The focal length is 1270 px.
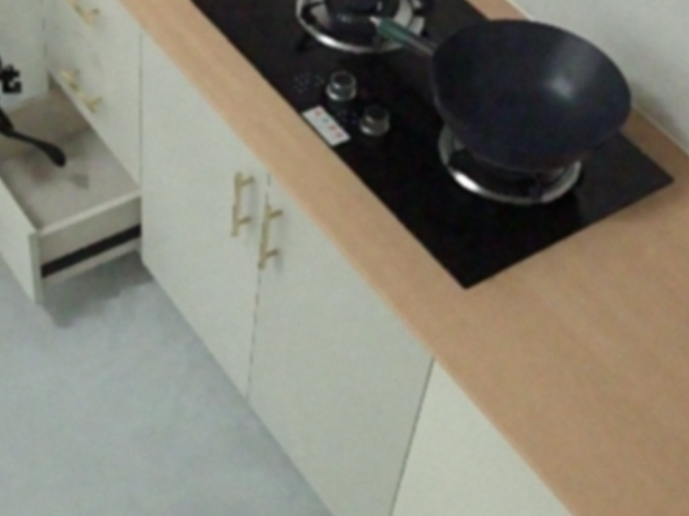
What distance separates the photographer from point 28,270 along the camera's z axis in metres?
2.463

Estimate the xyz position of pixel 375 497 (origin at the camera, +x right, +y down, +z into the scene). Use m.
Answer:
(0.050, 0.394, 2.112)

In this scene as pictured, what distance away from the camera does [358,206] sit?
186.6 cm

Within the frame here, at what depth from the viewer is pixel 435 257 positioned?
1.811m

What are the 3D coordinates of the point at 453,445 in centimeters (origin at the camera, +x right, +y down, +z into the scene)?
(15.3, 26.4, 181.7)

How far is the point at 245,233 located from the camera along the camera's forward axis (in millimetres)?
2132

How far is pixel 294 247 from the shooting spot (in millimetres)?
1996

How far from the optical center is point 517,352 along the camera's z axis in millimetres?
1724

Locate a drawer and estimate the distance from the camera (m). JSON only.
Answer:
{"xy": [121, 121], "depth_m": 2.415}

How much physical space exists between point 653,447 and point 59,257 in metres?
1.302

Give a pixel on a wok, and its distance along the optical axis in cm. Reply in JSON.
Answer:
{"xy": [561, 92], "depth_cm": 196.9}

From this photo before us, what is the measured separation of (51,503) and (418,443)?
0.821 meters

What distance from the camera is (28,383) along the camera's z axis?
8.300 feet

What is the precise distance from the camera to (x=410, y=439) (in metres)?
1.923
